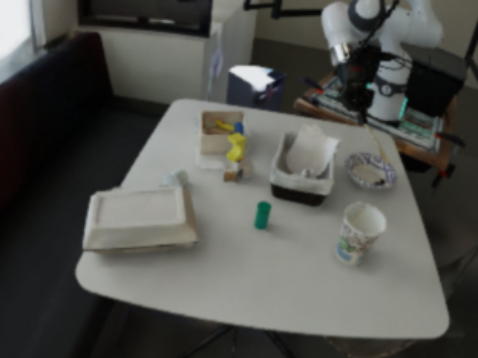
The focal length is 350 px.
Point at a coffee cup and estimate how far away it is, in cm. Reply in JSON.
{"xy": [359, 218], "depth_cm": 70.1}
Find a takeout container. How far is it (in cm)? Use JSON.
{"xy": [158, 227], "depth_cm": 61.6}
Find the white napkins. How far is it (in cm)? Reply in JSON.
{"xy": [301, 155], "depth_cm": 89.7}
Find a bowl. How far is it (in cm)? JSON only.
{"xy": [374, 164], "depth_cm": 96.8}
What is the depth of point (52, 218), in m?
0.980
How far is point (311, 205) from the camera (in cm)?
82.0
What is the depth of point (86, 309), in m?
0.767
